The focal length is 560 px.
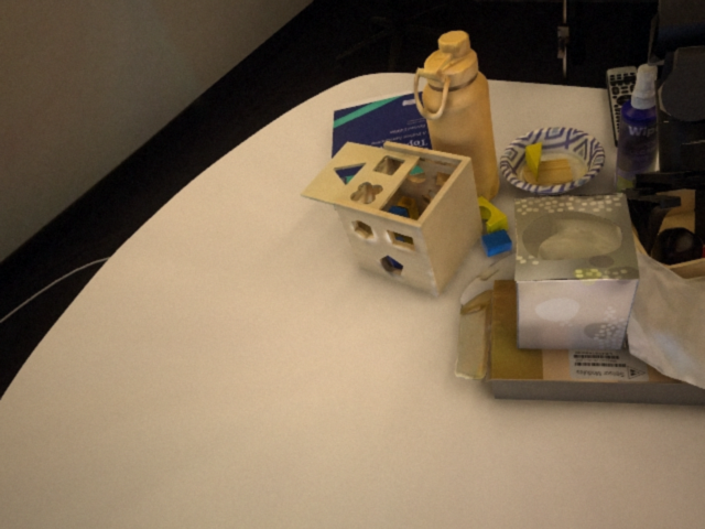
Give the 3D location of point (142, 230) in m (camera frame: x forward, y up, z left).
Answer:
(1.084, 0.065, 0.407)

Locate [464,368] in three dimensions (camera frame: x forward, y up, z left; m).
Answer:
(0.649, -0.121, -0.130)

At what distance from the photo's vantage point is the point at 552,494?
0.575 metres

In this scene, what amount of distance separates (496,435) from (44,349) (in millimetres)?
745

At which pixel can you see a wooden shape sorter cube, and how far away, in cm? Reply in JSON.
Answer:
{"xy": [437, 252], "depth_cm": 73.8}

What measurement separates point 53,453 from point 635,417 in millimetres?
756

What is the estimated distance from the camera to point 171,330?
884 mm

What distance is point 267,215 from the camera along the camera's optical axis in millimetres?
1009

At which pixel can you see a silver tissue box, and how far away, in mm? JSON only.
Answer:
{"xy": [589, 285], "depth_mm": 525}

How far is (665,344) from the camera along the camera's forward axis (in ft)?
1.912

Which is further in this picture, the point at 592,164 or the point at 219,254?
the point at 219,254

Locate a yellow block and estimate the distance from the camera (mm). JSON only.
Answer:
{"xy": [495, 218], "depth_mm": 808}

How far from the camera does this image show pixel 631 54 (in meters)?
1.048

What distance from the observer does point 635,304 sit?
1.971 feet

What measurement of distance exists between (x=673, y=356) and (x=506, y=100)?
61.1 cm

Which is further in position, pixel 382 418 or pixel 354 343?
pixel 354 343

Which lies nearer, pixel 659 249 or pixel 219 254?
pixel 659 249

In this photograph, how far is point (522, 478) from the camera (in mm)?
593

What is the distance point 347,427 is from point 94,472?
353 mm

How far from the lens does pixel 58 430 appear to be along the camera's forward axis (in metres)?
0.812
